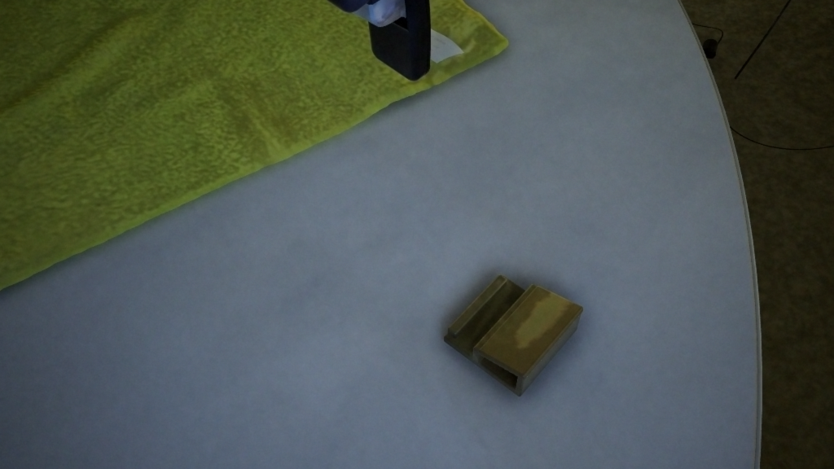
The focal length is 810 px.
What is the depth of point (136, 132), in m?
0.432
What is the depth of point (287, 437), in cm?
33.3
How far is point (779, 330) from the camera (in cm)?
117.3
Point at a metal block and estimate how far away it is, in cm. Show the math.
Location: (523, 320)
Opposite edges: (482, 369), (543, 287)
Apparent size = sqrt((543 - 482)^2 + (369 - 287)^2) = 102 px
Actual size: about 4.5 cm
Distance from the camera = focal length * actual size / apparent size = 810 * 4.5 / 102 = 35.7 cm
